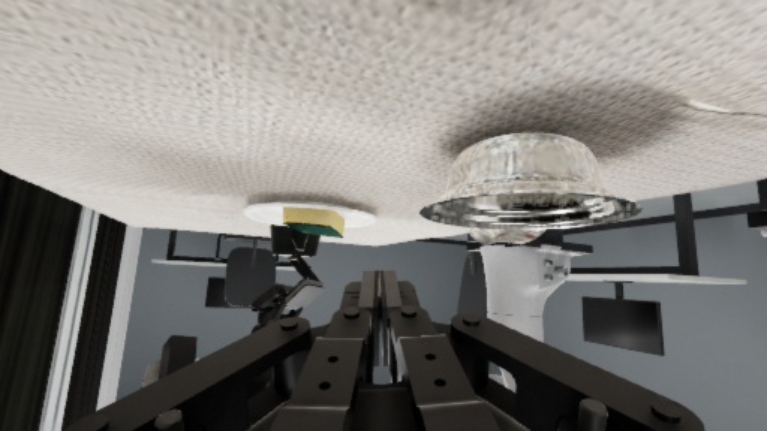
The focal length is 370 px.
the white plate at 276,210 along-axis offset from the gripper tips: 0.366m
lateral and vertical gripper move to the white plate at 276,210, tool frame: 0.140m left, 0.040m down
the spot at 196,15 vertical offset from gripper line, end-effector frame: 0.109m up
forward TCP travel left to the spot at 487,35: 0.007m
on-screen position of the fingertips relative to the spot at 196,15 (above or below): below
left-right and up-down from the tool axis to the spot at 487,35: 0.041m right, 0.103m up
